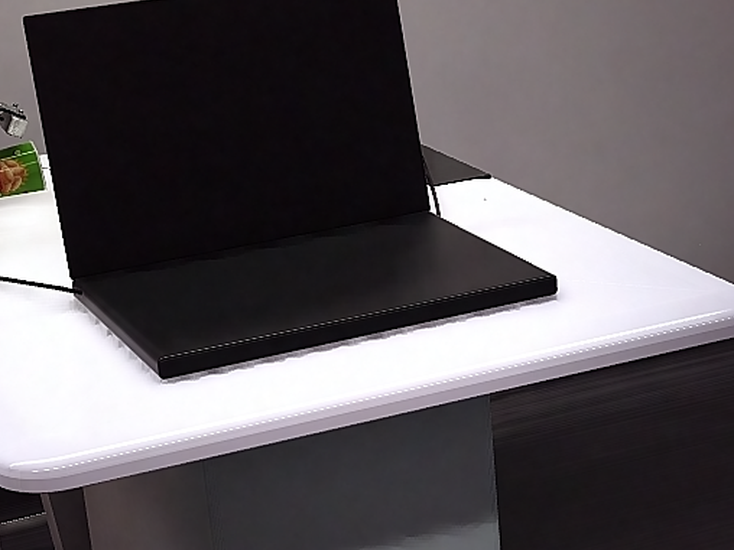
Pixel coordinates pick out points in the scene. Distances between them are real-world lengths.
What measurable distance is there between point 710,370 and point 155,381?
2.133 meters

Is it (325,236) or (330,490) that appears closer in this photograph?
(330,490)

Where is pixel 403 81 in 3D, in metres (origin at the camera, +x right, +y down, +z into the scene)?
(0.037, -0.195, 1.903)

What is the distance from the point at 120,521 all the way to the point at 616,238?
58.9 centimetres

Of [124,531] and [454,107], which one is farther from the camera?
[454,107]

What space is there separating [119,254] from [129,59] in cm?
18.5

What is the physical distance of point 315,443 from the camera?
5.481 feet

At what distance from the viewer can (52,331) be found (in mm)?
1699

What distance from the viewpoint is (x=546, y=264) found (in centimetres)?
179.2

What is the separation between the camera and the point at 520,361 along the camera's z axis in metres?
1.577

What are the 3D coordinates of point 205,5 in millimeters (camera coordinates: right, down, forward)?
(-155, -260, 1820)

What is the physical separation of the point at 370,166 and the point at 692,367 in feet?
5.874

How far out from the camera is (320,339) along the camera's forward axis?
5.286ft

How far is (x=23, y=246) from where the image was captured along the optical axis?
77.18 inches

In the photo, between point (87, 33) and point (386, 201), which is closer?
point (87, 33)

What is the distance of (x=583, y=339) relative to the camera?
160.6 cm

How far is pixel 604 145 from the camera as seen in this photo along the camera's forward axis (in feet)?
11.367

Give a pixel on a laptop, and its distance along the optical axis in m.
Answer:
(172,228), 1.812 m
